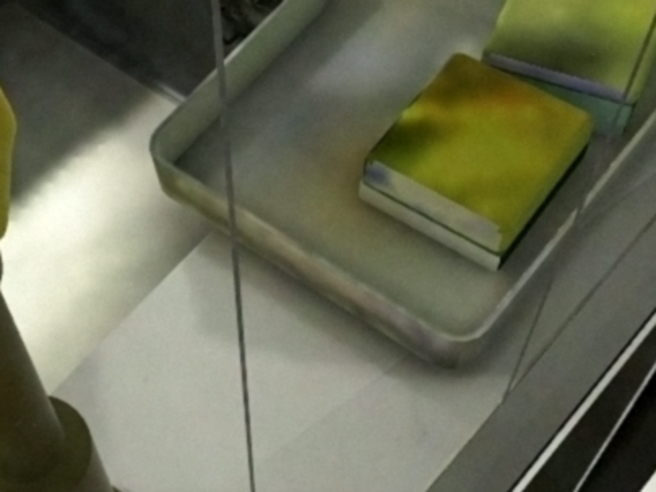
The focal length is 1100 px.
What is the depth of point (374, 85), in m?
0.512
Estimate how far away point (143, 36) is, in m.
0.811
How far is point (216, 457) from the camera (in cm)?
44.0
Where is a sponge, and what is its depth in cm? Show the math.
Pixel: (483, 181)
Opposite edges: (431, 236), (517, 79)
Apparent size = sqrt((517 - 431)^2 + (236 - 79)^2) = 179 px
True size: about 7.7 cm
Depth = focal length * true size / apparent size = 1100 * 7.7 / 179 = 47.3 cm
